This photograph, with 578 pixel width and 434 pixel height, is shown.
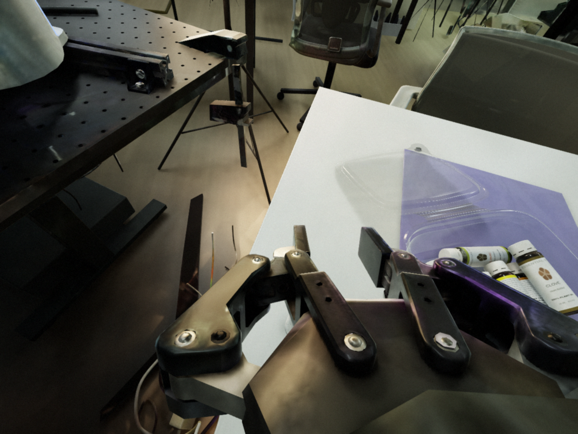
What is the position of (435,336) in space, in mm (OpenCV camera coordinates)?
(41, 33, 71)

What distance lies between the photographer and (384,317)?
87 millimetres

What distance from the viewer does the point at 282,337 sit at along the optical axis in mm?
243

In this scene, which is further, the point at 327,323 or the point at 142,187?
the point at 142,187

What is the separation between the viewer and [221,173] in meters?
1.34

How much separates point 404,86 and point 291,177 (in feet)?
1.73

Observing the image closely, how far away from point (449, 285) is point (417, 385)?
2.62 inches

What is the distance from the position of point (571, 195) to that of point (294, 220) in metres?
0.46

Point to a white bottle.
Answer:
(566, 298)

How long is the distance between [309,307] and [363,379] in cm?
2.7

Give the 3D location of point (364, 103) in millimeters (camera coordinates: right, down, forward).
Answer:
(149, -224, 501)

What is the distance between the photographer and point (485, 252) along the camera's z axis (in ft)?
0.96

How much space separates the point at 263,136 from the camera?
5.104 ft

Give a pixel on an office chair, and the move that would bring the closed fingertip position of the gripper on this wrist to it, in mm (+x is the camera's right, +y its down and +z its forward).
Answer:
(351, 19), offset (254, -909, 981)

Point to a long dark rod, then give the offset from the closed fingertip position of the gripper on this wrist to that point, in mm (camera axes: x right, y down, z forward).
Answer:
(87,11), offset (-395, -389, 293)

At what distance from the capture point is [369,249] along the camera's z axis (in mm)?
150

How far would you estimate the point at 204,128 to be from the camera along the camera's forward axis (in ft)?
3.91

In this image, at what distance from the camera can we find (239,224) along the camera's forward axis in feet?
3.87

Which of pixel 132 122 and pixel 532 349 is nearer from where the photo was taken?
pixel 532 349

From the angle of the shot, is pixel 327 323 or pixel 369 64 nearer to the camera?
pixel 327 323
